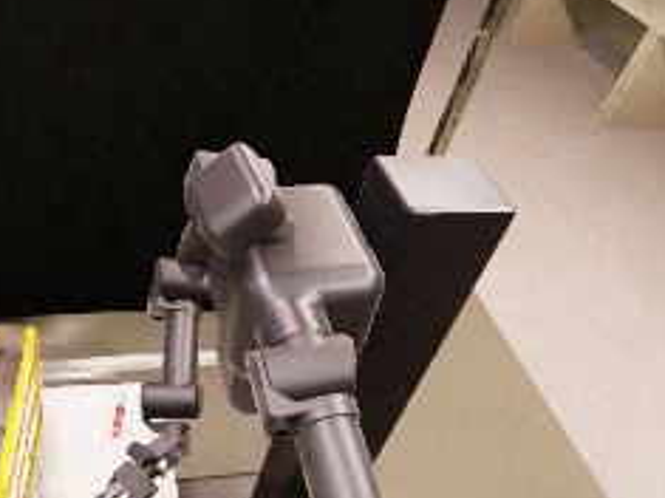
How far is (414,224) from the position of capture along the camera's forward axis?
1.020 meters

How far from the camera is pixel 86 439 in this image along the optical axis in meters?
1.452

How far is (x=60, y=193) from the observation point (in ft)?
7.242

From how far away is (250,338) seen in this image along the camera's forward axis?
994mm

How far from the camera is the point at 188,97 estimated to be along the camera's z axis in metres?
2.181

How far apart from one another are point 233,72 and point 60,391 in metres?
1.141

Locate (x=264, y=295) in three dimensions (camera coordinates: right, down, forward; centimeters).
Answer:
(-9.4, 6.5, 94.9)

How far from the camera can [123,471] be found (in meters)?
1.239

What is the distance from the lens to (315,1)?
2140mm

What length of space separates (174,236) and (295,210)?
150.8 centimetres

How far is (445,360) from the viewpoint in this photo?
294.0 cm

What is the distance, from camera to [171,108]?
2.179 metres

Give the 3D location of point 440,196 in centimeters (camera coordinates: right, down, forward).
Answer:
(14.5, -6.8, 105.2)

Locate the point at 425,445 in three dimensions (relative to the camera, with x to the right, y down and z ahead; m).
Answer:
(0.338, 0.722, 2.542)
